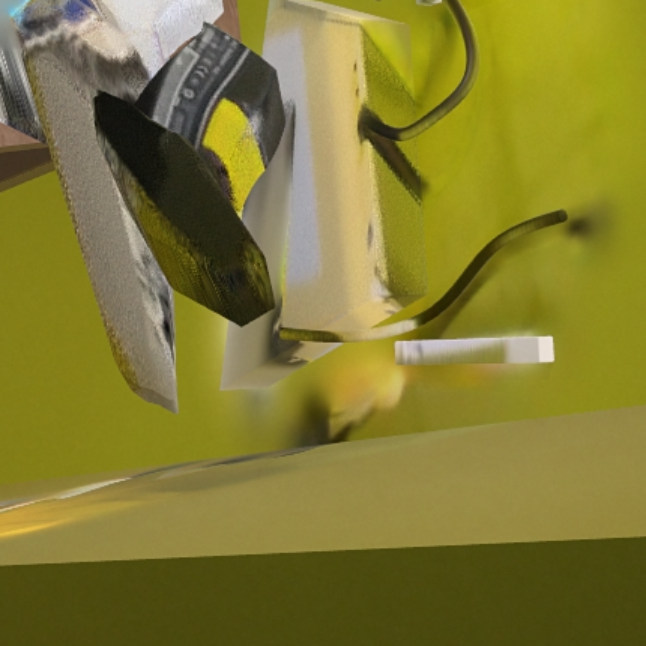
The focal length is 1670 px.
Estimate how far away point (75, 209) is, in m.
0.89
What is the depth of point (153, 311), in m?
0.93
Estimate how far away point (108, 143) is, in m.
0.85
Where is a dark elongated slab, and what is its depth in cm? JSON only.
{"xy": [141, 156], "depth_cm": 85.8}
